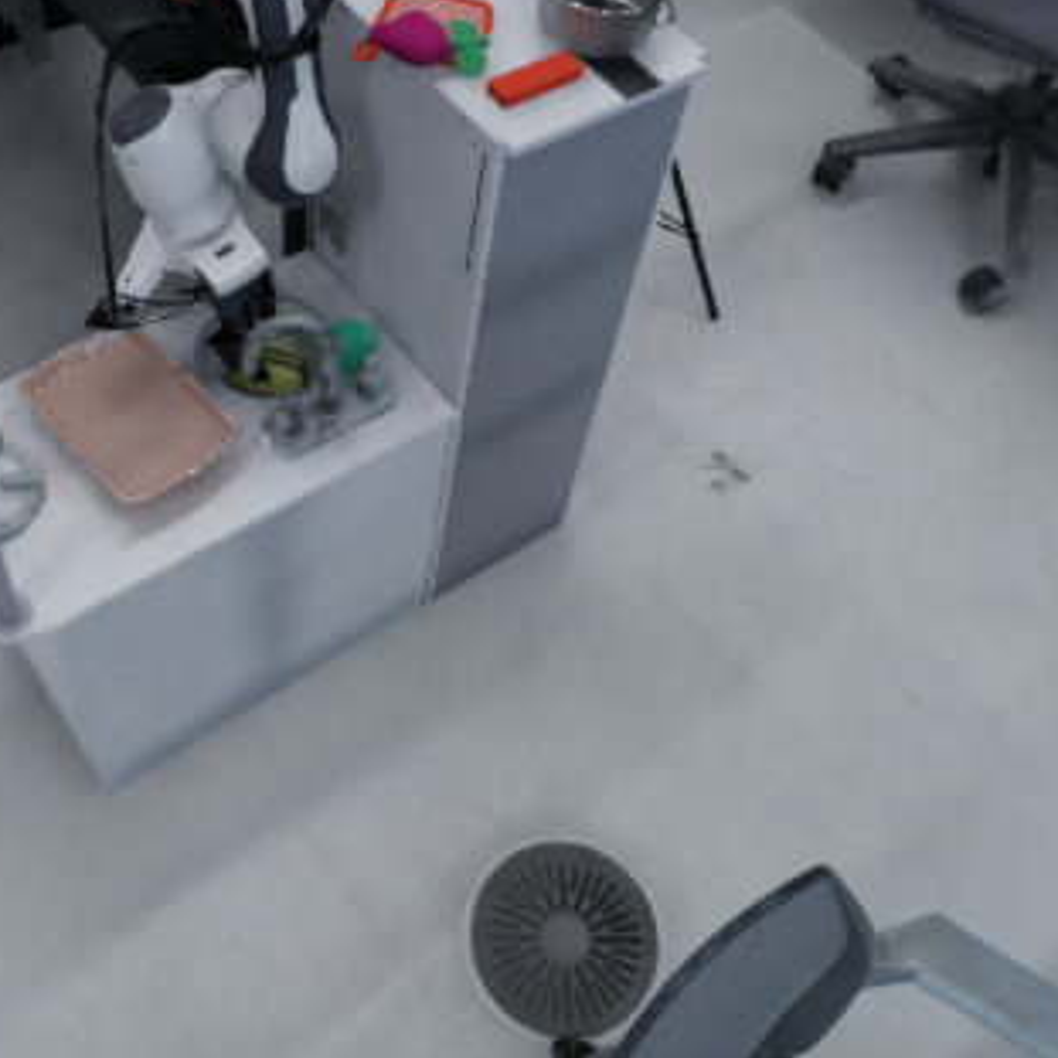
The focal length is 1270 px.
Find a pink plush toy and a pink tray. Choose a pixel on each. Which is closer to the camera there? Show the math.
Pink plush toy: pixel (409, 42), depth ≈ 112.0 cm
Pink tray: pixel (137, 416), depth ≈ 133.4 cm
Comparison: 112.0 < 133.4
Closer: pink plush toy
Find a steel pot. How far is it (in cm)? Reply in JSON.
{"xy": [580, 25], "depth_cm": 116.4}
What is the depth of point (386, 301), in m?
1.432
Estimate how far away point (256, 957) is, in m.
1.468
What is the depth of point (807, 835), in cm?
160.9
